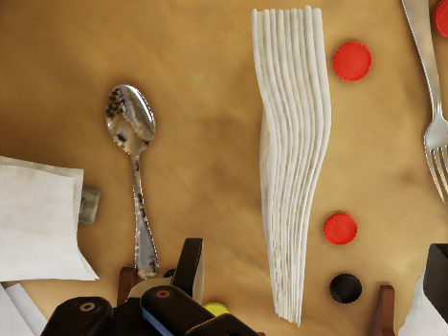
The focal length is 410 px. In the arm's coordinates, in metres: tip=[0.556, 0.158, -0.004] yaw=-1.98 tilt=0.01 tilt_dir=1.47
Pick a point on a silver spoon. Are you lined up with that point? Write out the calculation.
Silver spoon: at (138, 135)
Going straight down, the gripper lands at: (298, 213)
Gap right in the picture ≈ -0.123 m
Gap up in the picture ≈ 0.008 m
Picture right, in the arm's axes = (cos(yaw), sin(yaw)) = (cos(-1.98), sin(-1.98)) = (-0.398, -0.917)
Picture up, in the arm's axes = (-sin(yaw), cos(yaw)) = (0.917, -0.398)
Move = gap right × picture right + gap up × picture up = -0.123 × (-0.398, -0.917) + 0.008 × (0.917, -0.398) = (0.056, 0.110) m
New position = tip + move = (0.556, 0.158) + (0.056, 0.110) = (0.612, 0.268) m
Length of the move = √(0.056² + 0.110²) = 0.123 m
Lined up (within 0.02 m)? 0.123 ≥ 0.02, so no
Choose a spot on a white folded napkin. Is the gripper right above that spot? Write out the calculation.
White folded napkin: at (265, 36)
Going straight down, the gripper lands at: (298, 213)
Gap right in the picture ≈ -0.020 m
Gap up in the picture ≈ 0.084 m
Picture right, in the arm's axes = (cos(yaw), sin(yaw)) = (cos(-1.98), sin(-1.98)) = (-0.398, -0.917)
Picture up, in the arm's axes = (-sin(yaw), cos(yaw)) = (0.917, -0.398)
Move = gap right × picture right + gap up × picture up = -0.020 × (-0.398, -0.917) + 0.084 × (0.917, -0.398) = (0.085, -0.015) m
New position = tip + move = (0.556, 0.158) + (0.085, -0.015) = (0.641, 0.143) m
Length of the move = √(0.085² + (-0.015)²) = 0.086 m
Lined up (within 0.02 m)? 0.086 ≥ 0.02, so no
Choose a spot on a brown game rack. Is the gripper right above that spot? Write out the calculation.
Brown game rack: at (385, 303)
Going straight down, the gripper lands at: (298, 213)
Gap right in the picture ≈ 0.113 m
Gap up in the picture ≈ -0.152 m
Picture right, in the arm's axes = (cos(yaw), sin(yaw)) = (cos(-1.98), sin(-1.98)) = (-0.398, -0.917)
Picture up, in the arm's axes = (-sin(yaw), cos(yaw)) = (0.917, -0.398)
Move = gap right × picture right + gap up × picture up = 0.113 × (-0.398, -0.917) + (-0.152) × (0.917, -0.398) = (-0.184, -0.043) m
New position = tip + move = (0.556, 0.158) + (-0.184, -0.043) = (0.372, 0.115) m
Length of the move = √((-0.184)² + (-0.043)²) = 0.189 m
Lined up (within 0.02 m)? 0.189 ≥ 0.02, so no
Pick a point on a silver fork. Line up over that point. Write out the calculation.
Silver fork: at (416, 18)
Going straight down, the gripper lands at: (298, 213)
Gap right in the picture ≈ 0.109 m
Gap up in the picture ≈ 0.108 m
Picture right, in the arm's axes = (cos(yaw), sin(yaw)) = (cos(-1.98), sin(-1.98)) = (-0.398, -0.917)
Picture up, in the arm's axes = (-sin(yaw), cos(yaw)) = (0.917, -0.398)
Move = gap right × picture right + gap up × picture up = 0.109 × (-0.398, -0.917) + 0.108 × (0.917, -0.398) = (0.056, -0.143) m
New position = tip + move = (0.556, 0.158) + (0.056, -0.143) = (0.612, 0.015) m
Length of the move = √(0.056² + (-0.143)²) = 0.154 m
Lined up before moving (within 0.02 m)? 0.154 ≥ 0.02, so no
